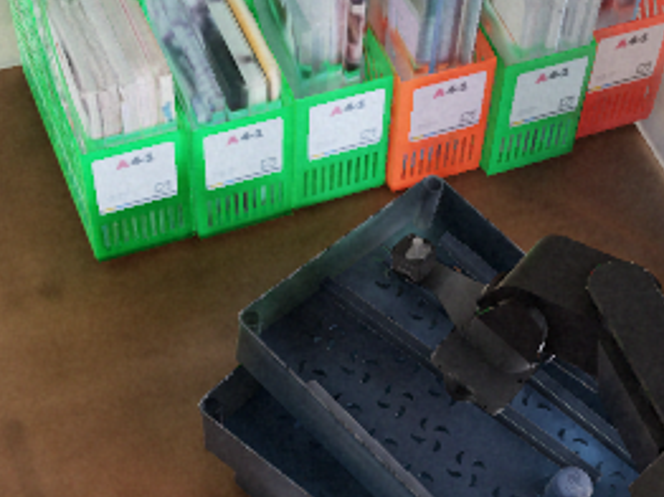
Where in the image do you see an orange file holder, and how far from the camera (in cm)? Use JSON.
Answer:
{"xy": [449, 107], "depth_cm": 136.3}

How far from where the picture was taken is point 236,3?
4.362 feet

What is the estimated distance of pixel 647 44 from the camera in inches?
55.38

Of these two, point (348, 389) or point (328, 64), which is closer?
point (348, 389)

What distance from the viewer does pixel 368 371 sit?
1.166 m

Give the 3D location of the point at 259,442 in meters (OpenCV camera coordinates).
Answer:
(-0.059, 0.157, 1.174)

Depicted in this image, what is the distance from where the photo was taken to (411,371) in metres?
1.171

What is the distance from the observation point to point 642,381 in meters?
0.895

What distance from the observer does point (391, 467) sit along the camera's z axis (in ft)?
3.615

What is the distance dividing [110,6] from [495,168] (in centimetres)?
40.6

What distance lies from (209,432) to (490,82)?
0.440 metres

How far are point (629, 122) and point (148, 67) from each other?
0.519 m

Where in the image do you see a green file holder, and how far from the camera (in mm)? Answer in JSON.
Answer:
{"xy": [269, 135], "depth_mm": 1308}

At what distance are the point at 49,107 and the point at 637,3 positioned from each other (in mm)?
578

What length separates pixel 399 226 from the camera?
1244 millimetres

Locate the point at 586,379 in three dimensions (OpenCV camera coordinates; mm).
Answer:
(207, 106, 1173)

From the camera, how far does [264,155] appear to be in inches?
52.21
